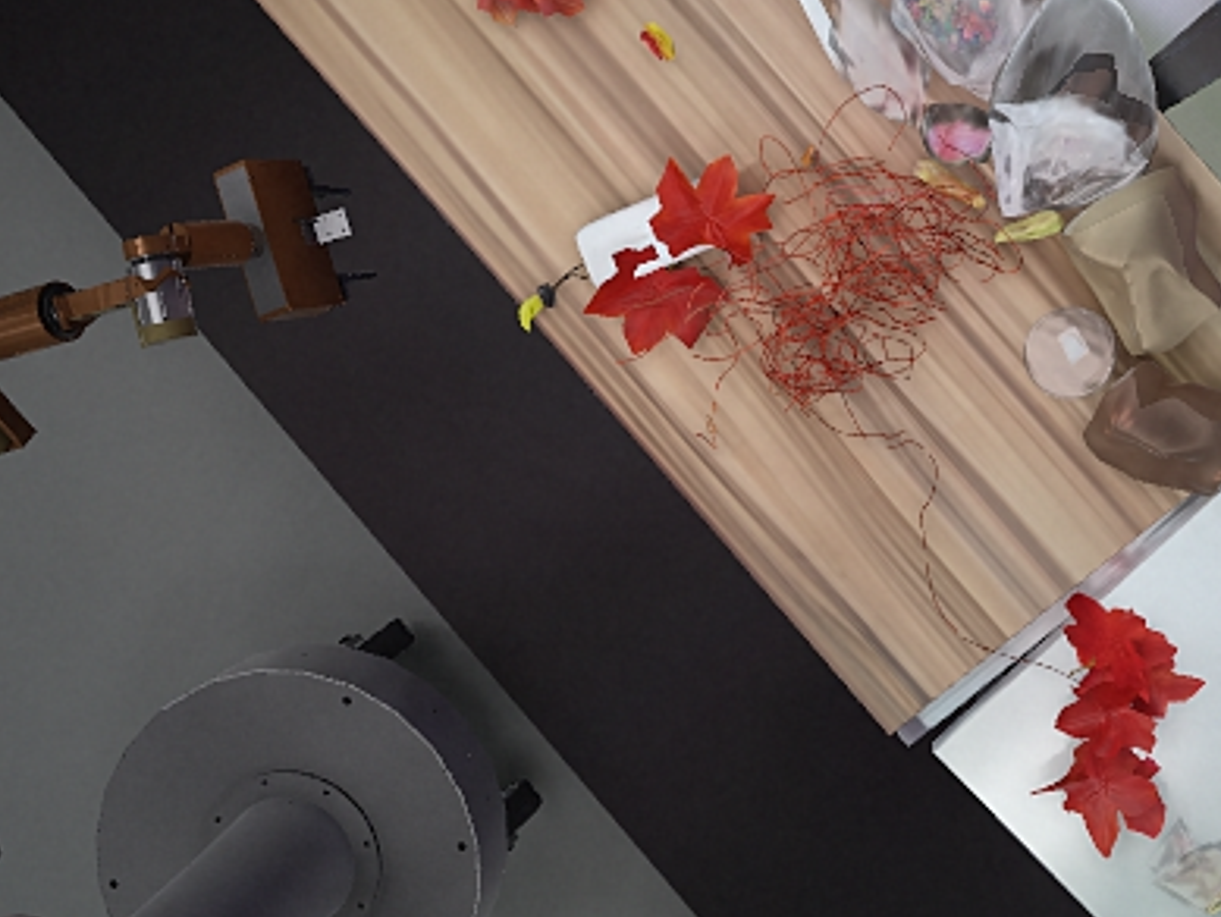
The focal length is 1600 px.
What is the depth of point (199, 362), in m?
2.47
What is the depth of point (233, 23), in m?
2.40
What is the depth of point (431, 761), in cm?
213.0
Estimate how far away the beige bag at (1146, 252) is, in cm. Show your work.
Real size ≈ 14.9 cm
Endpoints: (1111, 193), (1192, 329)
Size in pixels = √((1192 - 1111)² + (329 - 193)²) = 158 px
Depth = focal length × real size / size in pixels = 1600 × 14.9 / 158 = 150.9 cm
